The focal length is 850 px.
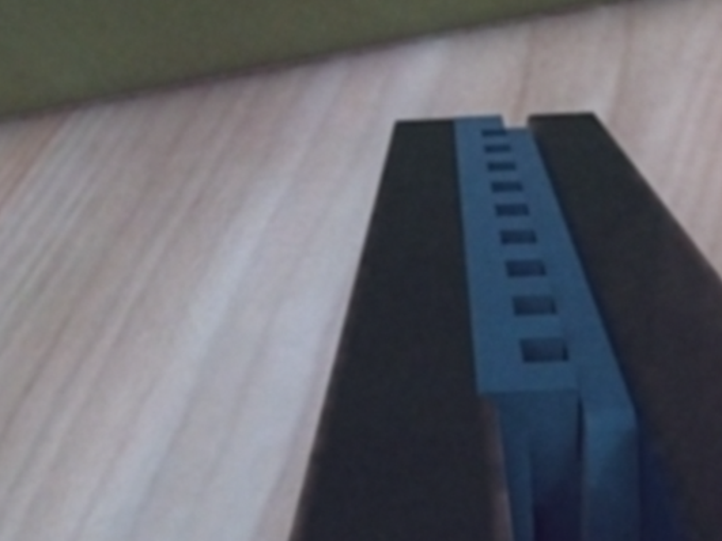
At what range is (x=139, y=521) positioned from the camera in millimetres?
115

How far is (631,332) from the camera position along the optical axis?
0.04 m

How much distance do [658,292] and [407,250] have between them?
1.4 cm

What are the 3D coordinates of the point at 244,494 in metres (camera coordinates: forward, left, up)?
(0.114, 0.015, -0.028)

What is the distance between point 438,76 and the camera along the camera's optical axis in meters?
0.14

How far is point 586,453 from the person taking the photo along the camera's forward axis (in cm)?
3.4

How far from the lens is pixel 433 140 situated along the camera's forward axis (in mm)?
65

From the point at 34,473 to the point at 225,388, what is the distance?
2.6 centimetres

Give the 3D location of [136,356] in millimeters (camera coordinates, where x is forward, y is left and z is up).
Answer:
(123, 31, -12)

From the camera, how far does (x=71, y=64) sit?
0.13 m

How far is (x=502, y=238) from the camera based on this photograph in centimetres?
4.9

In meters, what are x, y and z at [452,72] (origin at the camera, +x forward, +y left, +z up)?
(0.135, -0.015, 0.032)

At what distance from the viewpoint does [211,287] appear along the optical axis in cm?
12.6

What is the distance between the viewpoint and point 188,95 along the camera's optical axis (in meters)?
0.14
